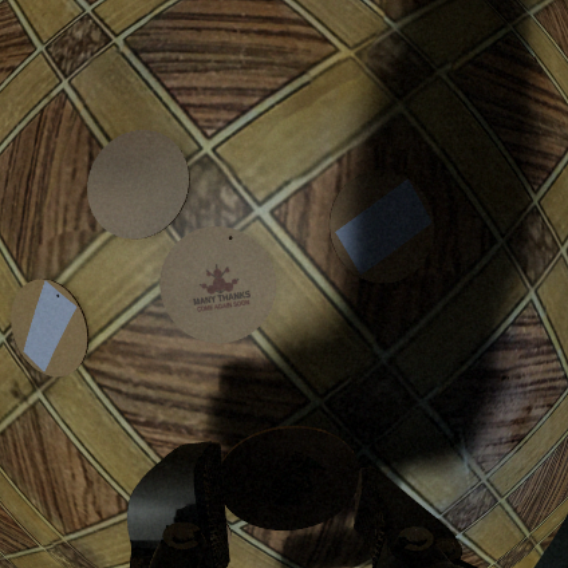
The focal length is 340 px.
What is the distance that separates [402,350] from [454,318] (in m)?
0.03

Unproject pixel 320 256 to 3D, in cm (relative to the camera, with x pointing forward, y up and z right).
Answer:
(15.5, 1.3, 1.7)

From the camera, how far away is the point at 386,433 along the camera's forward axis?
166 mm

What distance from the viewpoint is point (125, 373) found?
0.15 m

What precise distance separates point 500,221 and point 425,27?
121 millimetres

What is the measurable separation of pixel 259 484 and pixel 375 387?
7.8 cm

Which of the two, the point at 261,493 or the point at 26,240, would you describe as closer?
the point at 261,493

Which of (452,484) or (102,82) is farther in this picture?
(452,484)

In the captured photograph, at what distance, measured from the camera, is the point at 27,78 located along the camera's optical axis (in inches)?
5.25

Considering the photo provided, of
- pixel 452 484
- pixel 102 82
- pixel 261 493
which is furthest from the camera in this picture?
pixel 452 484

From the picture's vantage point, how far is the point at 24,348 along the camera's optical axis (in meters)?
0.15

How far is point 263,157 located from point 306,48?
2.58 inches

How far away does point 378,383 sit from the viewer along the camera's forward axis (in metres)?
0.16

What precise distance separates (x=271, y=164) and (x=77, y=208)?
0.10m

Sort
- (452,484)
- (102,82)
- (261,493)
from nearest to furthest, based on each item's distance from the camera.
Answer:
1. (261,493)
2. (102,82)
3. (452,484)

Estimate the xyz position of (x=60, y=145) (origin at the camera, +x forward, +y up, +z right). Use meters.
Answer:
(0.140, 0.071, -0.118)

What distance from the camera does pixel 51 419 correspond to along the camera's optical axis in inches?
6.10

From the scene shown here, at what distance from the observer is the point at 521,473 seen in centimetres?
18.0

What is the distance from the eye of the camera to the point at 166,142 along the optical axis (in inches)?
5.59

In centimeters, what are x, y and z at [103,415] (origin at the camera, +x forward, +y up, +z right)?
(15.6, -7.4, -9.5)

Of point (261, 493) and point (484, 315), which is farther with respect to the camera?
point (484, 315)

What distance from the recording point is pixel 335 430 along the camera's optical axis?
0.16m

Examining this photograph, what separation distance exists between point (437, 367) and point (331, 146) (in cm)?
12.5
